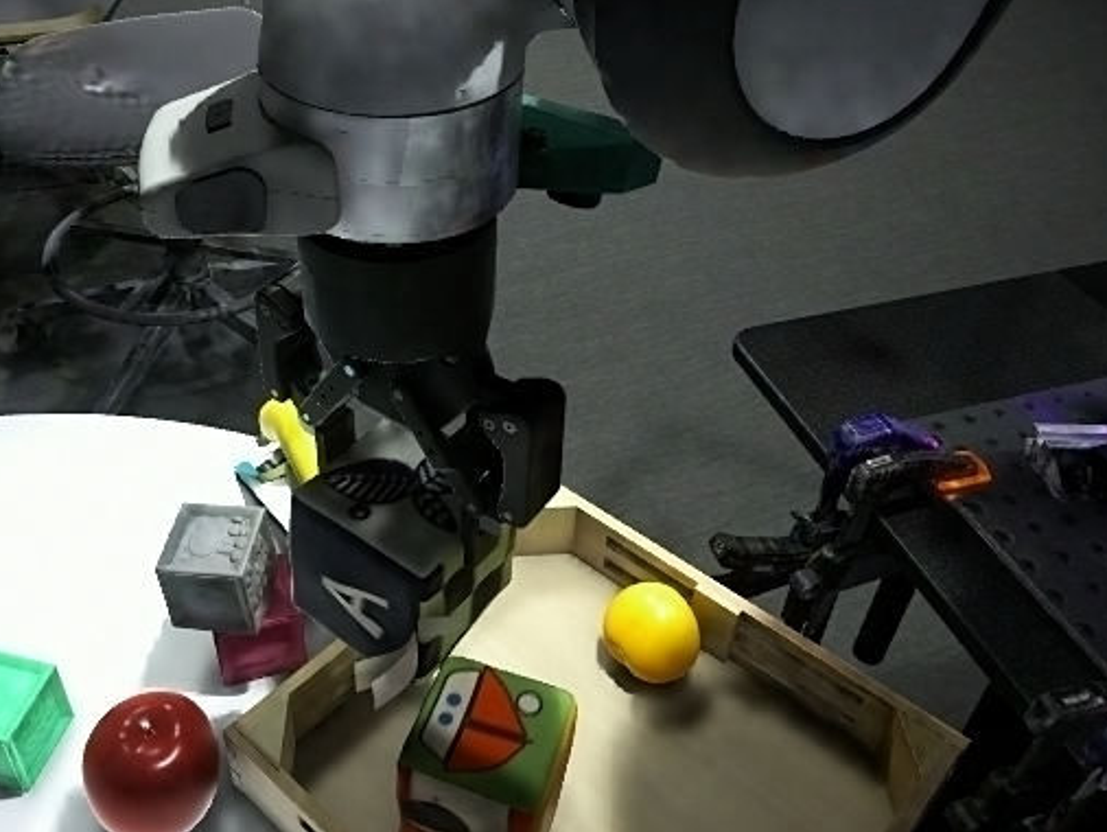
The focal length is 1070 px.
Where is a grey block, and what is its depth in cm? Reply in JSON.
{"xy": [202, 574], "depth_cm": 61.2}
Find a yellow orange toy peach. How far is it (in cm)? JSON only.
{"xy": [668, 633], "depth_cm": 64.6}
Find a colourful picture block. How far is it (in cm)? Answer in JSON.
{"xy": [497, 749], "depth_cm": 55.3}
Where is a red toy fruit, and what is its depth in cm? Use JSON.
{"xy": [176, 741], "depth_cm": 57.1}
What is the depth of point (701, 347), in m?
2.142
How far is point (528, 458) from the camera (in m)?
0.400
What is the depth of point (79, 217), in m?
2.068
